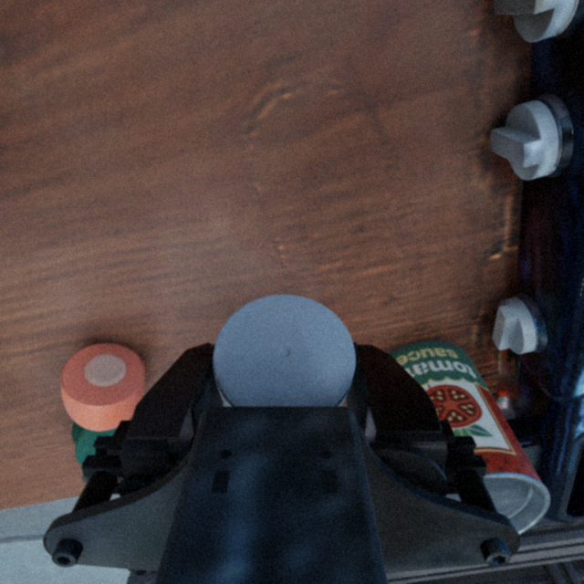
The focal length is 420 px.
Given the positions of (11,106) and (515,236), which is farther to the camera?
(515,236)

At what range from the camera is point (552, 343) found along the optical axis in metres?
0.195

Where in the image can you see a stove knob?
(537, 126)

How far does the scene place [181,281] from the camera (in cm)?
20.6

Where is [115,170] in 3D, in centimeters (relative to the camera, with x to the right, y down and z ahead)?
(-7.2, -5.0, 17.3)

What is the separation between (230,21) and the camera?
146mm

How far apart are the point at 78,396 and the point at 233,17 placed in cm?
17.0

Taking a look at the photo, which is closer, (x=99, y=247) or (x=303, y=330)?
(x=303, y=330)

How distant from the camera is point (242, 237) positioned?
0.194m

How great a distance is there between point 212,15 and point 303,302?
10.3cm

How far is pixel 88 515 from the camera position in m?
0.088

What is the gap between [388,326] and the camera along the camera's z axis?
0.756ft

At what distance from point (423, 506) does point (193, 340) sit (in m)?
0.164

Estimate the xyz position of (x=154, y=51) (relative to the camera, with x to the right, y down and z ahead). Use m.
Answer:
(-0.049, -0.085, 0.150)

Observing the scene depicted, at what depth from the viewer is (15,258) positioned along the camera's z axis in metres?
0.194

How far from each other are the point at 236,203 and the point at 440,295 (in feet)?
0.376

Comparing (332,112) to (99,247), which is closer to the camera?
(332,112)

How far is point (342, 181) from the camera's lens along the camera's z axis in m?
0.182
